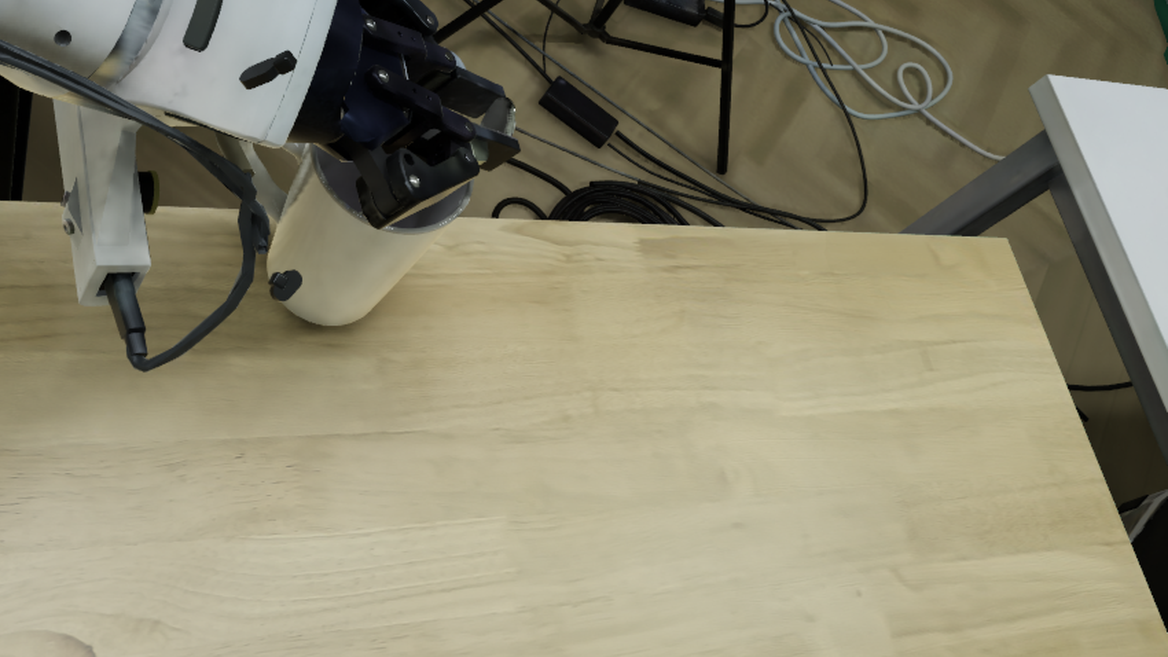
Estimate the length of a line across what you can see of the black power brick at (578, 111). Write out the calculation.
Real span ≈ 11.4 cm
Edge pixels: (548, 89), (610, 135)
Span in the image = √((610 − 548)² + (135 − 89)²) = 77 px
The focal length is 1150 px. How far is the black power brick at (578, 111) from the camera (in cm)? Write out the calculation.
Depth = focal length × real span ÷ span in the image = 1150 × 11.4 ÷ 77 = 170.3 cm
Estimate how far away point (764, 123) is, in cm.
187.1
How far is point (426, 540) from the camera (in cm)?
61.5
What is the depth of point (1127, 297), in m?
0.886
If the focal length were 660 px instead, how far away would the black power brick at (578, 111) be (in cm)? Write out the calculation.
Depth = focal length × real span ÷ span in the image = 660 × 11.4 ÷ 77 = 97.7 cm
